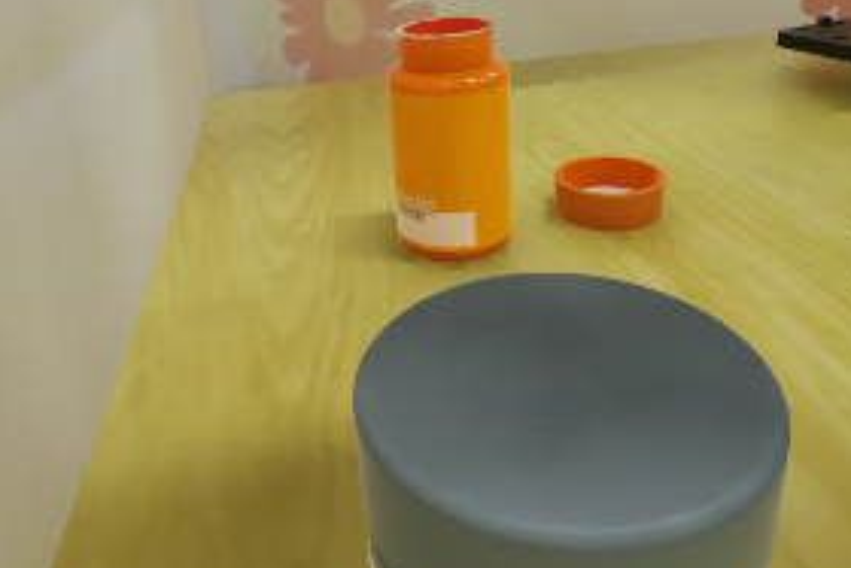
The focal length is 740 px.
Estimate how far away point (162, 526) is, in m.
0.198
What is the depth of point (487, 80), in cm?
28.8
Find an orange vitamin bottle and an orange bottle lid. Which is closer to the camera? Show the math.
Orange vitamin bottle: at (442, 126), depth ~ 29.0 cm
Orange bottle lid: at (594, 198), depth ~ 32.8 cm
Depths: 29.0 < 32.8
Closer: orange vitamin bottle
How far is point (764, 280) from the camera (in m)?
0.285
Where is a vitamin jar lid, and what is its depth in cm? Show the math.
Pixel: (658, 417)
Opposite edges: (358, 467), (787, 467)
Size in pixels = 787 - 358 = 429 px
Physical size ~ 4.4 cm
Depth = focal length * physical size / size in pixels = 740 * 4.4 / 429 = 7.6 cm
